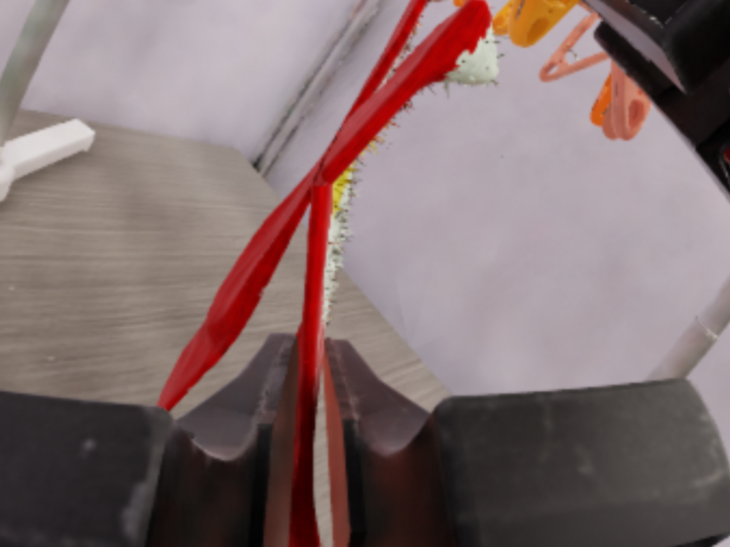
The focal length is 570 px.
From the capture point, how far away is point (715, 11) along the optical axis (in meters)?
0.089

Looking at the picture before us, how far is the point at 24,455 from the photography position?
0.030 metres

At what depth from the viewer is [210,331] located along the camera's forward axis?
0.213m

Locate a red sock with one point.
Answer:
(227, 310)

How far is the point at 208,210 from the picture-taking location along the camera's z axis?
612mm

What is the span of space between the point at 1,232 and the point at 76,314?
94mm

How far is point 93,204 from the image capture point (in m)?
0.483

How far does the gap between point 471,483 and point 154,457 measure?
0.019 metres

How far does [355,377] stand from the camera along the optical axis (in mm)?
110

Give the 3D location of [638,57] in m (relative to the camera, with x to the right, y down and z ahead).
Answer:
(0.095, -0.070, 0.171)

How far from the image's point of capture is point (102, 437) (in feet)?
0.105

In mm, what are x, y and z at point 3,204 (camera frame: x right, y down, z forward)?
(-293, -52, 399)

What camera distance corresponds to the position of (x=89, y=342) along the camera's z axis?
0.363 meters

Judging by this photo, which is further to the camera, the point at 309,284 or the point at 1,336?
the point at 1,336

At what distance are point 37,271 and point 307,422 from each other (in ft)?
1.150

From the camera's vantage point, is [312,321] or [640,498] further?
[312,321]

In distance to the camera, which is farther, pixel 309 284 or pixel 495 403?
pixel 309 284

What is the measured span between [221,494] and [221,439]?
0.069 ft
